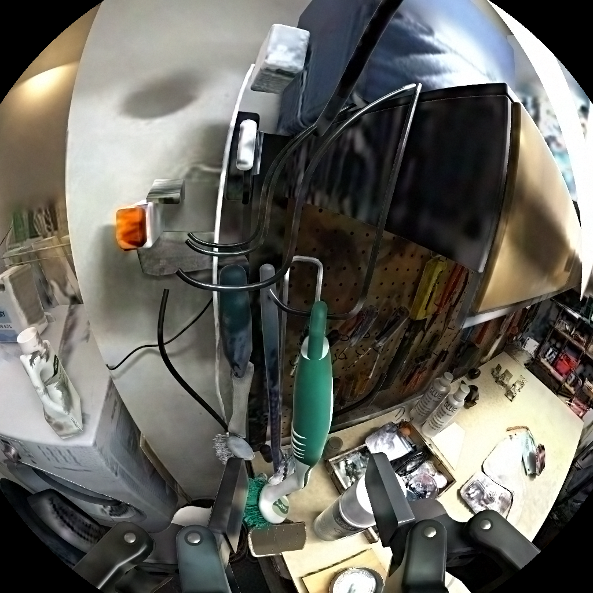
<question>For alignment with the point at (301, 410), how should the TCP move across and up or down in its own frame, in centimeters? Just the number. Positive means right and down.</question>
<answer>[-0.2, -2.1]</answer>
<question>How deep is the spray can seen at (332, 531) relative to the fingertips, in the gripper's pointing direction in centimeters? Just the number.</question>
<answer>11.2</answer>
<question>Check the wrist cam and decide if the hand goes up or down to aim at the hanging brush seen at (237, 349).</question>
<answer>up</answer>
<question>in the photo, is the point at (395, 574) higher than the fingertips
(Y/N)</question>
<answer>N</answer>
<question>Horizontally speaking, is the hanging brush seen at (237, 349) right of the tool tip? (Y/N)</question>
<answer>N</answer>
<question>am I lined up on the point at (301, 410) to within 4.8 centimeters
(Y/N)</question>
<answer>Y</answer>
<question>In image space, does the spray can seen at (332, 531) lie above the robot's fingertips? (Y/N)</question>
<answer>N</answer>
